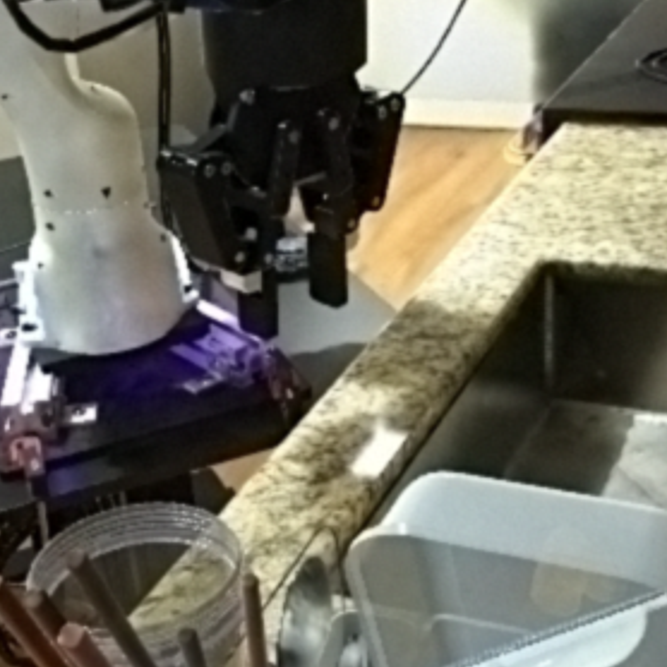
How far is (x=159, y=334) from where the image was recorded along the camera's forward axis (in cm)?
126.5

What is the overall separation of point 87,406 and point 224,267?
699 millimetres

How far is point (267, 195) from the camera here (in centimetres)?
59.4

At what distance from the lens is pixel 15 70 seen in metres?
1.120

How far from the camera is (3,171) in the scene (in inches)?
77.65

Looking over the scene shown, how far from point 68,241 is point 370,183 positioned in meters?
0.625

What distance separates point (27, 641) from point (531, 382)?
35.69 inches

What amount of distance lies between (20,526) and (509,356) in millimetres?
458

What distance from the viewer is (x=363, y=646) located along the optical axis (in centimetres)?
48.8

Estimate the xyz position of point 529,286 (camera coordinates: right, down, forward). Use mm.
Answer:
(177, -42, 1205)

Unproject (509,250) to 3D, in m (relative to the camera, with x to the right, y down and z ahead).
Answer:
(0.166, -0.078, 1.251)

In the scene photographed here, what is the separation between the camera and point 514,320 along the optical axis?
3.818 ft

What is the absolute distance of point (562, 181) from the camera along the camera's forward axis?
4.601 ft

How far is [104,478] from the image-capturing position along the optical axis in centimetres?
116.8
